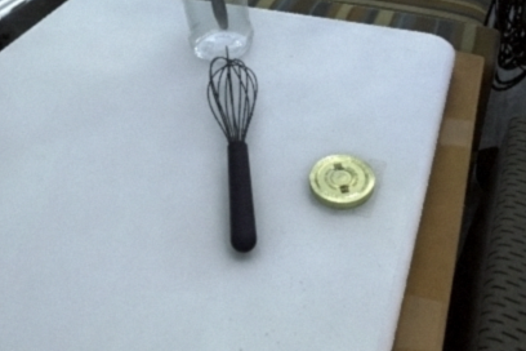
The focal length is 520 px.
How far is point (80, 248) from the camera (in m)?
0.482
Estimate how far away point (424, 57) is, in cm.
68.1
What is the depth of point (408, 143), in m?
0.565
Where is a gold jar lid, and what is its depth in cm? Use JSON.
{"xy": [329, 174], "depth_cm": 52.3}
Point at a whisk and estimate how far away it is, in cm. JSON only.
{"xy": [240, 235], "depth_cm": 45.7}
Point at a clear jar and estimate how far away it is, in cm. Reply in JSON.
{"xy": [219, 23], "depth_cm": 64.9}
